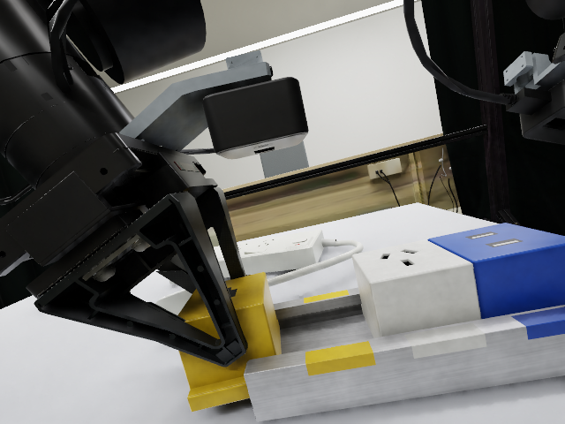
deeper of the blue block at (510, 279) and the white power cord at (305, 271) ... the white power cord
the rail at (321, 370) depth estimate ... 11.6 cm
viewer distance to the socket at (420, 297) ... 11.8 cm
farther object (pixel (447, 206) | pixel (252, 108)) ... pixel (447, 206)
